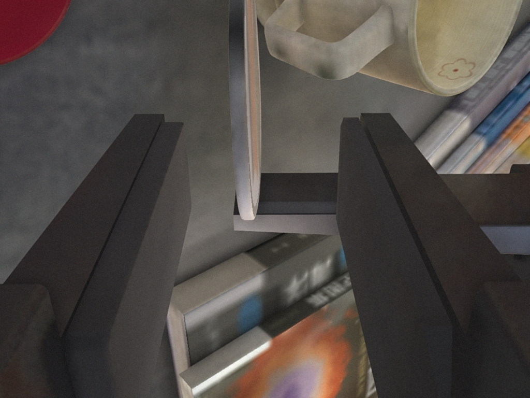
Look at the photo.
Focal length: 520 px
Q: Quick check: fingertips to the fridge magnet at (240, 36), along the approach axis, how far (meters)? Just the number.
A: 0.013
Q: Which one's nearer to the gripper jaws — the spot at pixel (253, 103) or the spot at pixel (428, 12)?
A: spot at pixel (253, 103)
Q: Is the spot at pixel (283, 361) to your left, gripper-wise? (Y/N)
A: N
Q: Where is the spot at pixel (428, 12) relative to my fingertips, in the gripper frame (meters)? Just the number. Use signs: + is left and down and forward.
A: (-0.090, 0.018, 0.226)
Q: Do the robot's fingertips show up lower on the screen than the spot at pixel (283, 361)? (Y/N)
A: N
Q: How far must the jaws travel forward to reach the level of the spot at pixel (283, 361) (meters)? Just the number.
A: 0.188
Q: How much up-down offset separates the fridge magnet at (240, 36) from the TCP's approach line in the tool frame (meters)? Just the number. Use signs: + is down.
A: -0.016
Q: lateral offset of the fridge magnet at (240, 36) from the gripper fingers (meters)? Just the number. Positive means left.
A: 0.003
